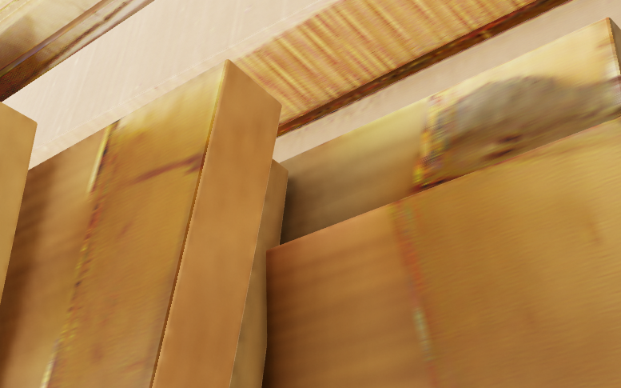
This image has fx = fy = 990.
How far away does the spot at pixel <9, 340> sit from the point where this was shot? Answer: 439 mm
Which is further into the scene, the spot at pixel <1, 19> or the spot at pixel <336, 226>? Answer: The spot at pixel <1, 19>
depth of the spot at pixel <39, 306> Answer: 436 mm
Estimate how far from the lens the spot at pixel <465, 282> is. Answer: 389 mm
